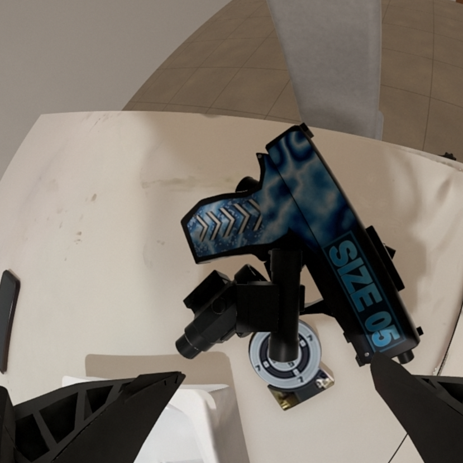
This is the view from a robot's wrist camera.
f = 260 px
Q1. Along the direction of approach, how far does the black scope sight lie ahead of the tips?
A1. 58 mm

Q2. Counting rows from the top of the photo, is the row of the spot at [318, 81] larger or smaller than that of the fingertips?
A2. smaller

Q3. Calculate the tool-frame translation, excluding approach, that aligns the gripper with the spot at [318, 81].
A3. right: 51 mm, up: 216 mm

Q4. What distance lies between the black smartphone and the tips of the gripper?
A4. 435 mm

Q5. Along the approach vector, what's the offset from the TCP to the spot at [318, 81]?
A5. 141 mm

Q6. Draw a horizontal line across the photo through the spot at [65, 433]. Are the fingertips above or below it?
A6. above

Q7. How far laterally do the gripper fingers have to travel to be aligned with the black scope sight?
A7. left: 34 mm

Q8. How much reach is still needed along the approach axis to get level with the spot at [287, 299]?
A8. 41 mm

